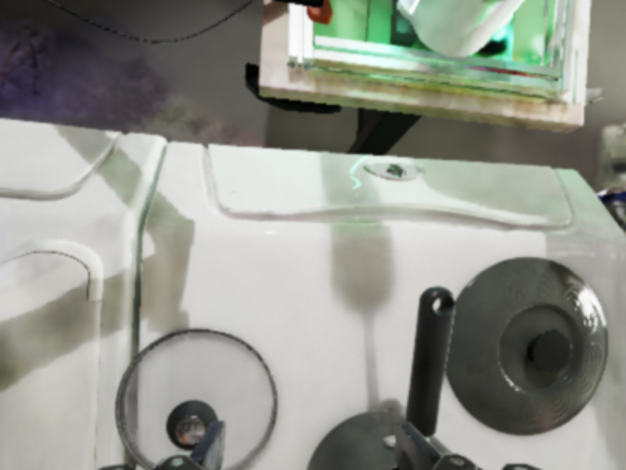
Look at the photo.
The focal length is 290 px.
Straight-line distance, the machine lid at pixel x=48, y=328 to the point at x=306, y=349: 29.9cm.
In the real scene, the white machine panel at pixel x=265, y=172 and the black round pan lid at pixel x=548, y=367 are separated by 44.7cm, point to point.
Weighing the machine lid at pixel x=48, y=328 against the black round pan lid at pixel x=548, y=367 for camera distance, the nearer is the machine lid.
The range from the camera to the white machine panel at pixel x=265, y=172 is 42.2cm.
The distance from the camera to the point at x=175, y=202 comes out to 36.7cm.
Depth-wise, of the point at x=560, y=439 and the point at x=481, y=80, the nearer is the point at x=560, y=439.
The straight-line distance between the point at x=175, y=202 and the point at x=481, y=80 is 53.9cm.
